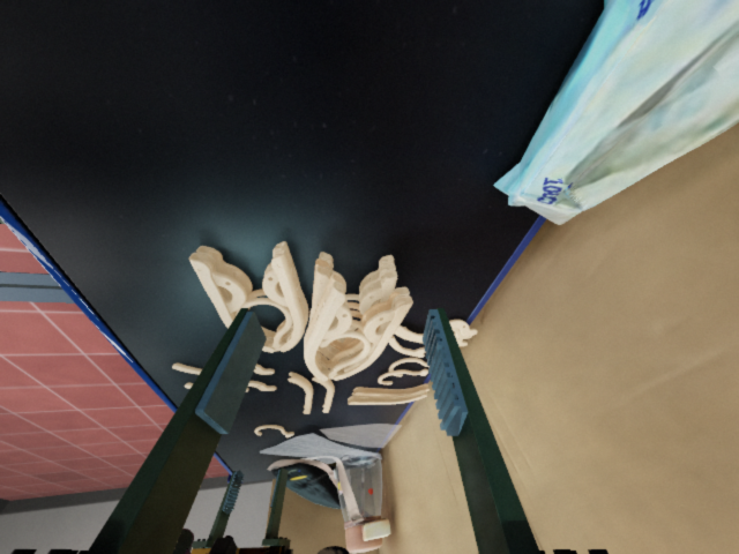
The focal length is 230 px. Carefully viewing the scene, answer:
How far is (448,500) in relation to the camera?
347 mm

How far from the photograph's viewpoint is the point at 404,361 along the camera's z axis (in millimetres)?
334

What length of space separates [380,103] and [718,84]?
156mm

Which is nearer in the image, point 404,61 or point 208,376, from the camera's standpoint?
point 208,376

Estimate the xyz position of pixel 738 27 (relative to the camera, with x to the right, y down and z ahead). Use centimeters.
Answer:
(15.2, -10.3, 9.7)

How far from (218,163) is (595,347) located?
0.301m

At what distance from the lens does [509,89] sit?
0.144m

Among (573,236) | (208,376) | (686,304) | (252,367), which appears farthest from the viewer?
(573,236)

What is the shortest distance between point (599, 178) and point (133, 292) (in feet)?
1.169

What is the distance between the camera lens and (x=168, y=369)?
0.284m

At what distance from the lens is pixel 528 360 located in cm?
24.0

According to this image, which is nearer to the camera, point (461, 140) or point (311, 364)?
point (461, 140)

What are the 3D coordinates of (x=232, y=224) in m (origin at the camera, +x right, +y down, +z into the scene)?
(-0.103, -0.040, 0.177)

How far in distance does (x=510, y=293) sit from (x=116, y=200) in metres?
0.350

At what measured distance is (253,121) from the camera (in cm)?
13.8

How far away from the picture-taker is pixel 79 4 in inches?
4.06

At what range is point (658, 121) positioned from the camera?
12.0cm
